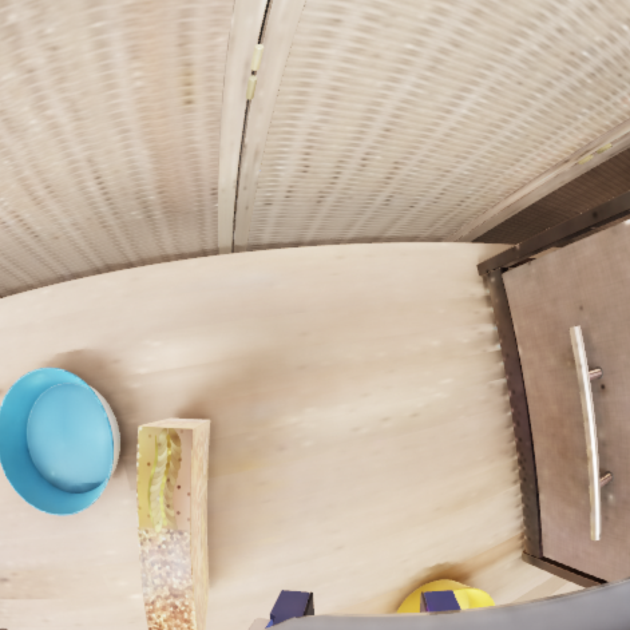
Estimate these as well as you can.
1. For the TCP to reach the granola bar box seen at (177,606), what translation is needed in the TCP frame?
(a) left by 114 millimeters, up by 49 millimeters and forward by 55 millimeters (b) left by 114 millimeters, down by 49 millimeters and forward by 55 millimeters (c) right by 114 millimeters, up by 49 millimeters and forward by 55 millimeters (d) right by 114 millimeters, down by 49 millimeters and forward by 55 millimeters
b
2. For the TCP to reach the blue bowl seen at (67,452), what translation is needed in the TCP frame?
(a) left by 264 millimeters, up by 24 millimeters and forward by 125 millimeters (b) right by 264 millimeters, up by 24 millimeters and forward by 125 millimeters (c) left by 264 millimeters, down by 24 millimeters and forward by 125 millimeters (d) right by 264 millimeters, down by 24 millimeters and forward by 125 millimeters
a
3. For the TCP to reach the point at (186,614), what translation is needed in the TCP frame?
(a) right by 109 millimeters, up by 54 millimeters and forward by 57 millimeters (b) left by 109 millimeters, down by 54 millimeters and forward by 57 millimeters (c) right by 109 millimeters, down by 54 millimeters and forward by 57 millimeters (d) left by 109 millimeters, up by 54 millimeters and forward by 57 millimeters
b
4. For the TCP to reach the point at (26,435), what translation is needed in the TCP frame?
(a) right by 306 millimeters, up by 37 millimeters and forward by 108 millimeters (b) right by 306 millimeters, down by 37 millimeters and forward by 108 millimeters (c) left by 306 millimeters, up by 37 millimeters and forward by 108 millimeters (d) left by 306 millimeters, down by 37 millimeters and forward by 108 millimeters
c
